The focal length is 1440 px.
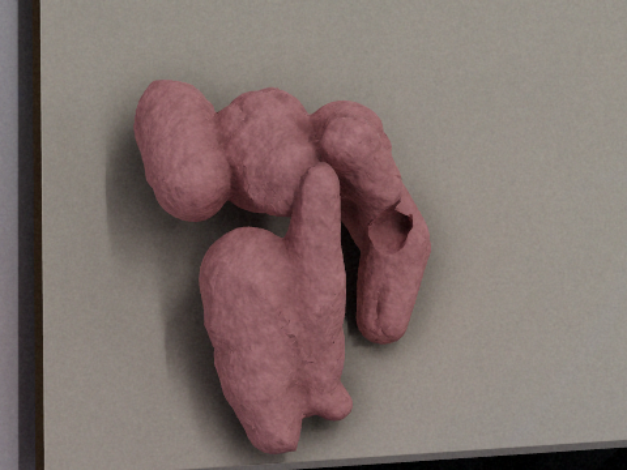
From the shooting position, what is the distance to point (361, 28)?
59.4cm

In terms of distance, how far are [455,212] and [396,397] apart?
3.08 inches

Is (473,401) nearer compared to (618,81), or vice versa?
(473,401)

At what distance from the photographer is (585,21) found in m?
0.596

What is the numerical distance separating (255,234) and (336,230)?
30 millimetres

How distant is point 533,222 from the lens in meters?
0.567

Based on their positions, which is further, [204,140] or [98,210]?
[98,210]

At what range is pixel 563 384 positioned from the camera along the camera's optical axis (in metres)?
0.546

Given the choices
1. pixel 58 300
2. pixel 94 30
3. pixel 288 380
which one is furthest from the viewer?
pixel 94 30

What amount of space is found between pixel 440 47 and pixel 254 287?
14.8 centimetres

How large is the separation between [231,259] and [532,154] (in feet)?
0.458

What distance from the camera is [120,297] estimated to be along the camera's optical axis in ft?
1.826

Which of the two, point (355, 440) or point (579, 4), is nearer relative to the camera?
point (355, 440)

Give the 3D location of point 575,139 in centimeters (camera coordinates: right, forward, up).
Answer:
(10.5, 57.9, 3.8)

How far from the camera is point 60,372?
0.547 m

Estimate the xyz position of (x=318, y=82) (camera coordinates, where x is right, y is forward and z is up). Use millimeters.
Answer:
(2, 586, 62)

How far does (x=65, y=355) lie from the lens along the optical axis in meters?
0.549

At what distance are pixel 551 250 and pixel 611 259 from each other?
2.4 cm

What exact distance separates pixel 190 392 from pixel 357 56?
154 millimetres

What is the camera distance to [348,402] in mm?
528

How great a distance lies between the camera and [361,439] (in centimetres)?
53.9

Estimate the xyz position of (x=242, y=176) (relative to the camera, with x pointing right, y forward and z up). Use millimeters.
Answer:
(-26, 520, 21)

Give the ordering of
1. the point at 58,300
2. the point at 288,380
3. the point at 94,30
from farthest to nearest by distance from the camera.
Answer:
the point at 94,30 > the point at 58,300 > the point at 288,380
